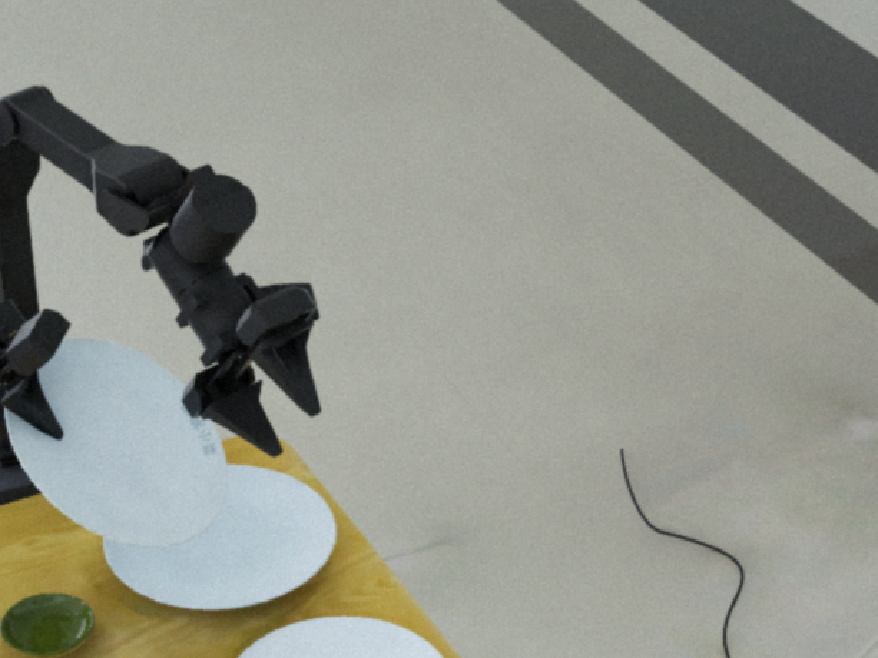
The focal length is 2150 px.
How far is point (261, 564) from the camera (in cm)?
213.0
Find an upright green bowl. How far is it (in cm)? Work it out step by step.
Position in the image: (46, 630)
Edge pixels: (0, 625), (94, 625)
Span in the image = 94 - 0 = 94 px
Actual span ~ 9.0 cm
Distance from the camera = focal length * actual span / span in the image = 2150 * 9.0 / 94 = 205.9 cm
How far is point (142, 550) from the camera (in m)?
2.145
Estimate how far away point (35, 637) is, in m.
2.052
